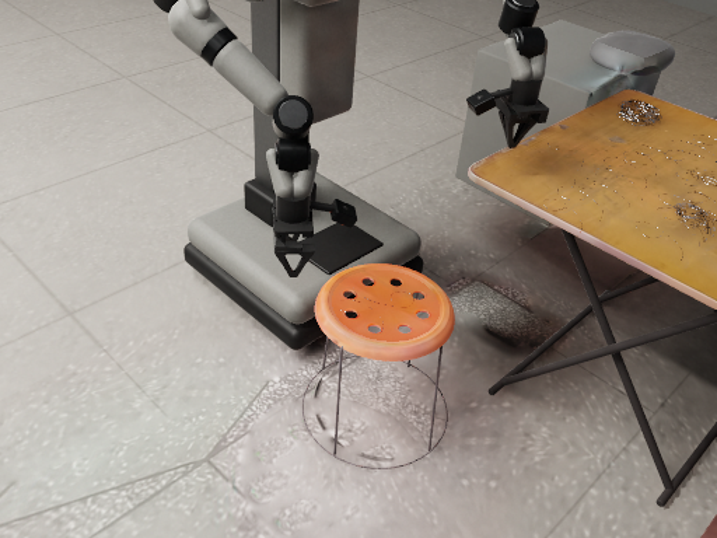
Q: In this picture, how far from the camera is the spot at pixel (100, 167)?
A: 2.38 metres
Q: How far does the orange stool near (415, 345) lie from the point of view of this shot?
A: 1.33 metres
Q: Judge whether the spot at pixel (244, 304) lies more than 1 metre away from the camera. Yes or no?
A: Yes
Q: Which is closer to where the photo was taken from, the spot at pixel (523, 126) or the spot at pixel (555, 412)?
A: The spot at pixel (523, 126)
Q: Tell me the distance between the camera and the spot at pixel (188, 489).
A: 1.43 metres
